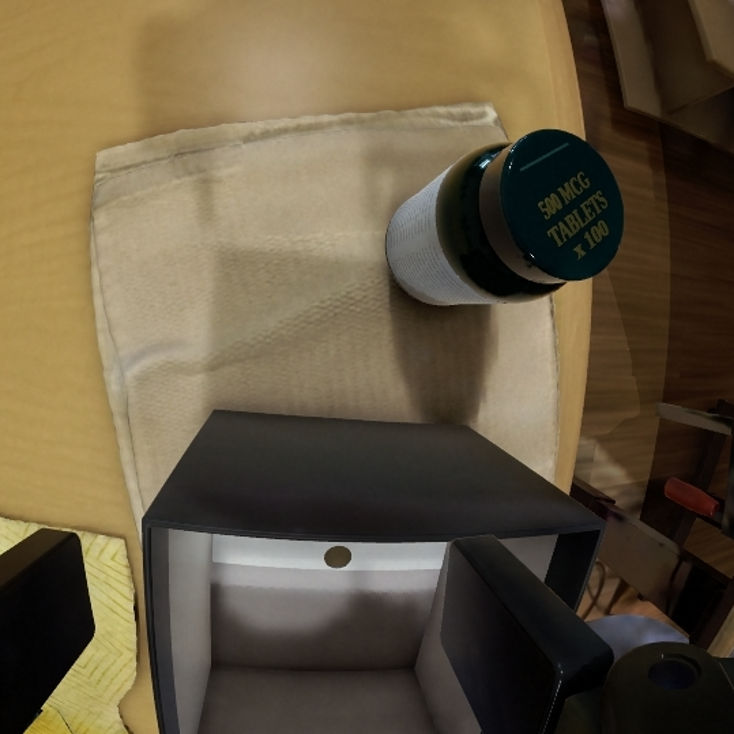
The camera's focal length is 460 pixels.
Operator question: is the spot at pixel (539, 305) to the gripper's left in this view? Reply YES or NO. NO
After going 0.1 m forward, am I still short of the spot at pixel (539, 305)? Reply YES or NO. YES
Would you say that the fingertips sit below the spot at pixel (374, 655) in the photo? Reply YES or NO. NO
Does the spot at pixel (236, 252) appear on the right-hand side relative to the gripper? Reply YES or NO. NO
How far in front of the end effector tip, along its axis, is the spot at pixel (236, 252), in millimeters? 123
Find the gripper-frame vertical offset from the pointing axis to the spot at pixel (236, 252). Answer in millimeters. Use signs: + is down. -85
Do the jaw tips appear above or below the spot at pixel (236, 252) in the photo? below
